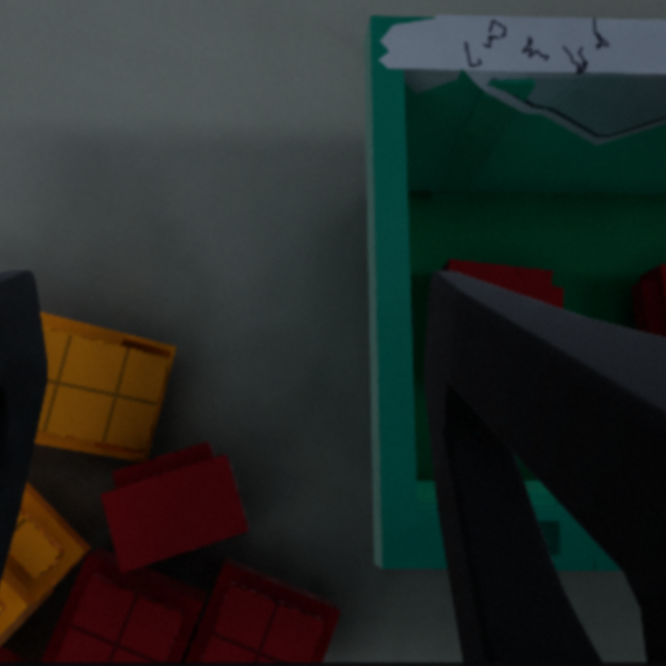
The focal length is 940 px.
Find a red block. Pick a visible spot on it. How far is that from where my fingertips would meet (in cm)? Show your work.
Where the fingertips would meet: at (234, 323), depth ≈ 10.7 cm
Red block: at (208, 497), depth ≈ 22.7 cm
Forward = object depth - fingertip depth = 22.7 - 10.7 = 12.0 cm
Right of the fingertips ≈ -1.5 cm
Down from the fingertips ≈ 5.1 cm
Straight-line distance = √(forward² + right² + down²) = √(12.0² + (-1.5)² + 5.1²) = 13.1 cm
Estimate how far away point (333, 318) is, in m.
0.272
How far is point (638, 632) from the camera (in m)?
0.257
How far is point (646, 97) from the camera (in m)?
0.221
